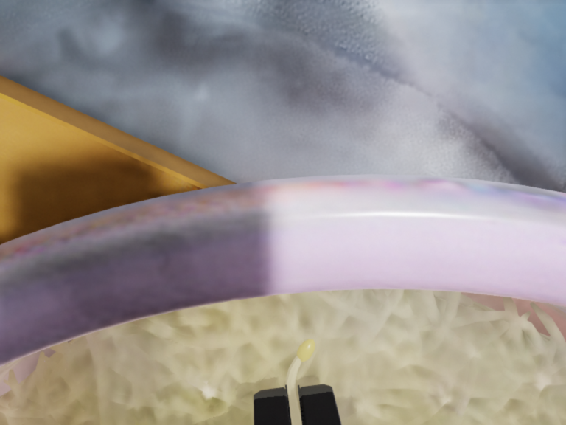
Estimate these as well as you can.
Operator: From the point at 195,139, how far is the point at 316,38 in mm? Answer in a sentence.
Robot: I'd say 57 millimetres.
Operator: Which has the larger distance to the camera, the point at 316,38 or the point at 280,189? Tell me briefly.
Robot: Probably the point at 316,38.
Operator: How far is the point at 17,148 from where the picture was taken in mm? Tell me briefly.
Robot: Approximately 220 millimetres.
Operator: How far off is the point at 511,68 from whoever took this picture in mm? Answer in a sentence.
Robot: It's 241 millimetres away.
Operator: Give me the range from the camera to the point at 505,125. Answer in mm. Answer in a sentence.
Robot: It's roughly 248 millimetres from the lens.
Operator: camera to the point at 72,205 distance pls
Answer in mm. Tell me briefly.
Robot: 227 millimetres from the camera.
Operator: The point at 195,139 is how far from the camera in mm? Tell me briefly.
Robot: Approximately 244 millimetres.
